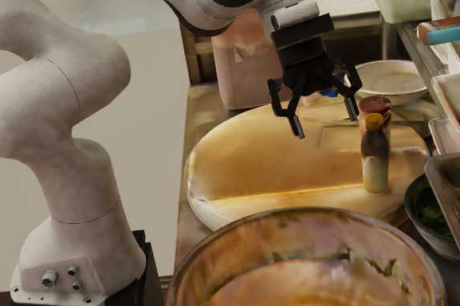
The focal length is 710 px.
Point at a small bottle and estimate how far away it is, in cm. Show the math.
Pixel: (374, 178)
Endpoints: (360, 149), (389, 151)
Size in the image = √((389 - 360)² + (151 - 149)²) = 29 px
Actual size ≈ 5.2 cm
Distance from the camera = focal length · actual size / size in the image = 710 · 5.2 / 29 = 127.3 cm
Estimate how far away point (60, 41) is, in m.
0.979
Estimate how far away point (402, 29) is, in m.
1.532
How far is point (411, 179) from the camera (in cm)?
135.5
